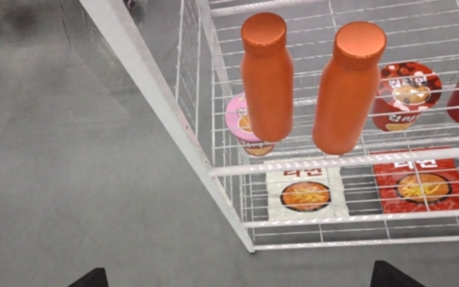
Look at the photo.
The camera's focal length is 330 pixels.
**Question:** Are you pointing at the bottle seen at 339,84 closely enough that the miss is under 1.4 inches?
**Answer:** Nope.

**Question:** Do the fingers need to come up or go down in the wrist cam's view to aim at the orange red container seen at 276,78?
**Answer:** Up.

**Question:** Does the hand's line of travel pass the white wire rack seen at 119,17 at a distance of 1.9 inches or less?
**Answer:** Nope.

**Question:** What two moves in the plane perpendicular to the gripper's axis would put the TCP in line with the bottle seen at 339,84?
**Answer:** Right 3.1 inches, up 1.0 inches.

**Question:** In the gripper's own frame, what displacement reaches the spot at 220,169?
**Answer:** Left 0.8 inches, down 3.4 inches, forward 9.5 inches.

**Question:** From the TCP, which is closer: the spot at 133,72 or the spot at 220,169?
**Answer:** The spot at 133,72.

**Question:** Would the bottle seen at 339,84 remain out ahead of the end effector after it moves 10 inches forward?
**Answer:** Nope.

